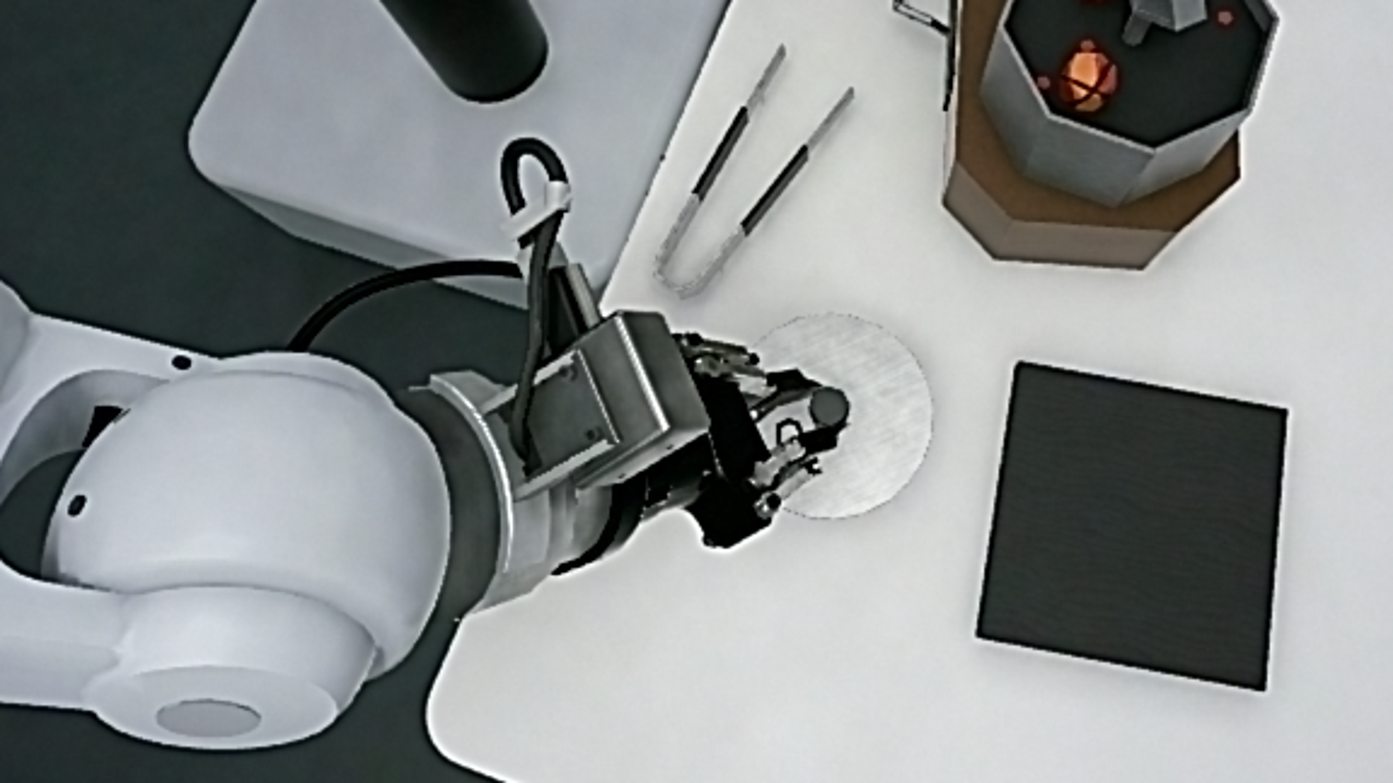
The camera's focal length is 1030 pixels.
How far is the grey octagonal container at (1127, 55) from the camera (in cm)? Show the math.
Physical span ≈ 13.3 cm
Edge pixels: (1003, 14), (1257, 99)
Span in pixels = √((1257 − 1003)² + (99 − 14)²) = 268 px
Depth = focal length × physical span / span in pixels = 1030 × 13.3 / 268 = 51.1 cm
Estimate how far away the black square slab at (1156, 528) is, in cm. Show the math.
Physical span ≈ 16.1 cm
Edge pixels: (994, 500), (1276, 550)
Span in pixels = √((1276 − 994)² + (550 − 500)²) = 286 px
Depth = focal length × physical span / span in pixels = 1030 × 16.1 / 286 = 58.0 cm
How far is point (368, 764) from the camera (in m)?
1.231
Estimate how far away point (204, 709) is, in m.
0.245
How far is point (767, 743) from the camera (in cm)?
56.9
